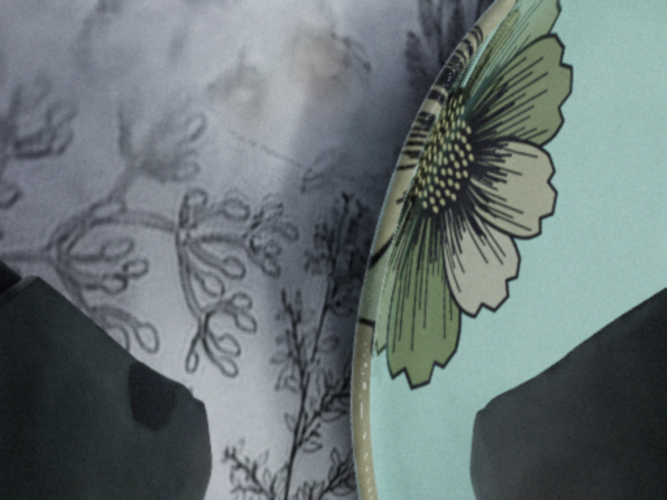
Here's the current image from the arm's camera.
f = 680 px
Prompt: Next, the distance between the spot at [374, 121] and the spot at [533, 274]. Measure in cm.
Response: 5.5 centimetres

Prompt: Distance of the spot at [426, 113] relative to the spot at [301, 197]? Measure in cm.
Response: 3.6 centimetres

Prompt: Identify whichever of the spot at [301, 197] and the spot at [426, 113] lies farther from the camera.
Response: the spot at [301, 197]

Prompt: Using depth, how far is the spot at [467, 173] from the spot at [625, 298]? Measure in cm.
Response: 6.7 centimetres

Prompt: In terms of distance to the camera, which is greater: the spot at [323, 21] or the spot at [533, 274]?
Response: the spot at [533, 274]

